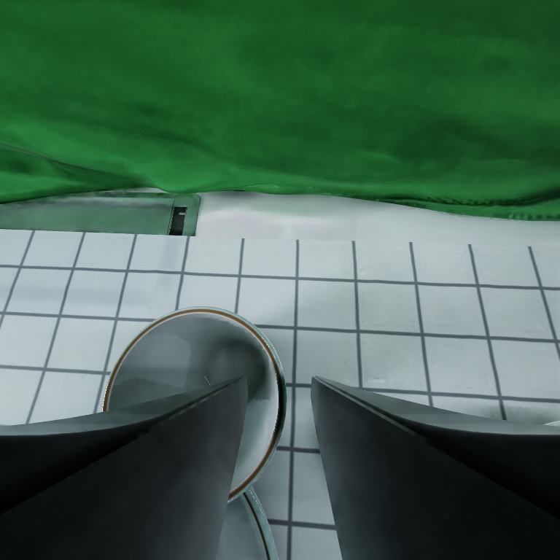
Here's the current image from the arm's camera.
in-hand camera vertical offset from the tool axis to the spot at column 12, row 158: 0.10 meters up.
distance from camera to the spot at column 12, row 158: 0.18 meters.
hand-frame displacement to the spot at column 359, row 272: 0.06 meters to the right, 0.01 meters up and 0.10 meters forward.
the spot at column 222, row 327 lateral side vs the fingertips: Left.
L/R of the spot at column 12, row 158 w.r.t. gripper: Left.
